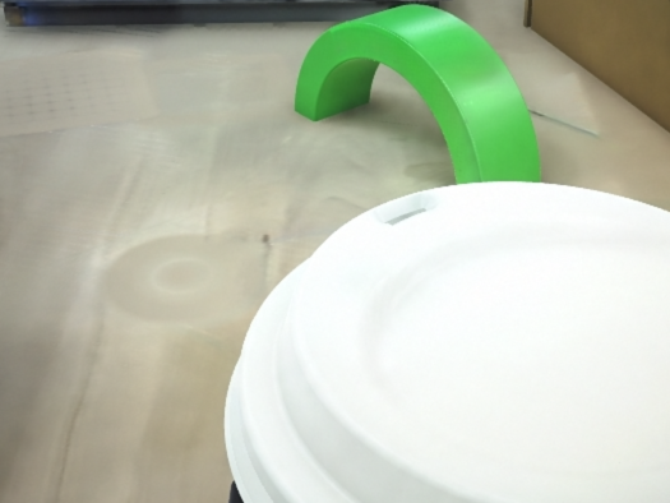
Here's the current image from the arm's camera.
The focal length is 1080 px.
Which is farther out, the green arch block at pixel (469,111) or the point at (161,82)?
=> The point at (161,82) is further.
Give me the direct distance from the green arch block at pixel (469,111) to the point at (64,292). Give it in centimeters.
=> Around 20 cm, point to point.
Has the point at (144,14) got more than 30 cm of space between it and the camera? True or false?
=> True.
What depth does the camera see the point at (222,7) at, in centimeters?
=> 72 cm from the camera.
Give me the range from the camera to the point at (622,312). Give it in centimeters.
=> About 13 cm.
distance from the point at (622,312) to the point at (349,227), in centimeters?
=> Estimated: 4 cm.
Need depth of the point at (64,292) from the camera. Give it in centimeters.
=> Roughly 46 cm from the viewpoint.
